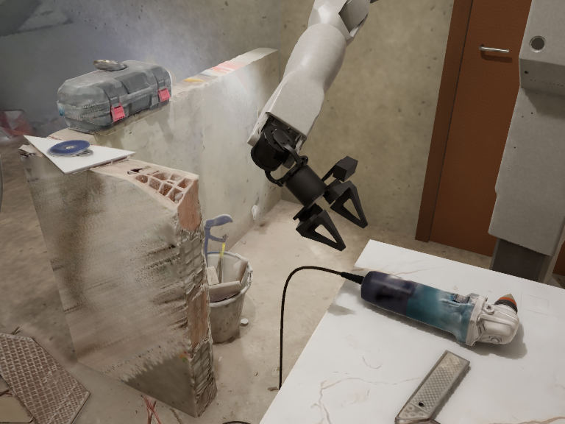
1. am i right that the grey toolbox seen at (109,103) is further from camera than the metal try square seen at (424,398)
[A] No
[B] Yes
B
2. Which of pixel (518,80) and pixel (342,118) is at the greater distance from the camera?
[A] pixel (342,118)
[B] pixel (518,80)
A
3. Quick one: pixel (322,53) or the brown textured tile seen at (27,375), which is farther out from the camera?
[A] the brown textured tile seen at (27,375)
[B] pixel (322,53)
A
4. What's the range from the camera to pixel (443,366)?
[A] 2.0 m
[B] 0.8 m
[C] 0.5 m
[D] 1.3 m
B
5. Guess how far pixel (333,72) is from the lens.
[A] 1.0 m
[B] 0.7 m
A
